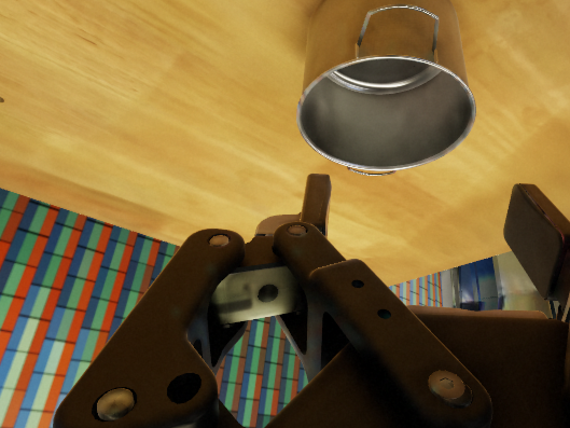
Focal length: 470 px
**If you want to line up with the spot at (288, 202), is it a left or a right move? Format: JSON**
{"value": "left"}

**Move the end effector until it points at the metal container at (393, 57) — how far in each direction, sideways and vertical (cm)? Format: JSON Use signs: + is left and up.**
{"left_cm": 0.3, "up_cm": 3.8}

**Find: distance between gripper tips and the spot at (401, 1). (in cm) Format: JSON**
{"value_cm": 11.6}

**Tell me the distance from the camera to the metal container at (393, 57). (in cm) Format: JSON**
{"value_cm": 21.3}

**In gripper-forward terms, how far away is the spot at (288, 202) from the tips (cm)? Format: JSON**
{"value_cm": 27.1}

